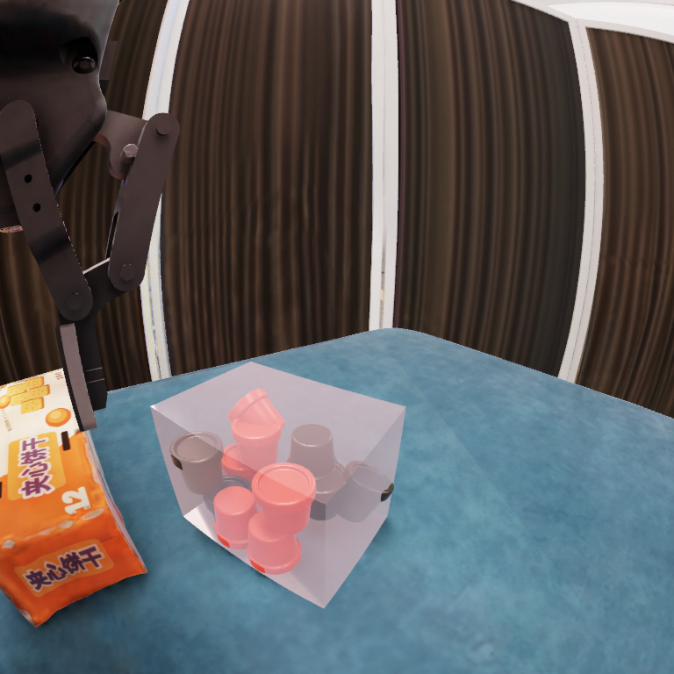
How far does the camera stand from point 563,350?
2.727ft

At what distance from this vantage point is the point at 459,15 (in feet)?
1.781

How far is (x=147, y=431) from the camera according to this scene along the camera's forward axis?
261 mm

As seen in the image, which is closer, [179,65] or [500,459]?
[500,459]

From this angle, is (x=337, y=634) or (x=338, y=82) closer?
(x=337, y=634)

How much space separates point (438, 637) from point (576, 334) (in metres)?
0.980

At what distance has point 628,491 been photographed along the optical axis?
0.578ft

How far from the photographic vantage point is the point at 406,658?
0.319 feet

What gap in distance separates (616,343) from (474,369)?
71.6 cm

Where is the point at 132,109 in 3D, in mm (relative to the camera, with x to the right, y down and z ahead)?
(-447, -497, 499)

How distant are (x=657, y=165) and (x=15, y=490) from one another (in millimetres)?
1305

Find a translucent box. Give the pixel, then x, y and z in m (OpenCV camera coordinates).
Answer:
[324, 463], at (-0.005, 0.049, 0.120)

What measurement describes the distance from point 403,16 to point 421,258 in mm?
681

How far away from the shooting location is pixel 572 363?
833mm

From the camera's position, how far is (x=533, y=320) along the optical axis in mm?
806

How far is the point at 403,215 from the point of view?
2.409 feet

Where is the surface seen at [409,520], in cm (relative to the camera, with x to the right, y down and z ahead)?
(4.7, 11.9, 18.7)
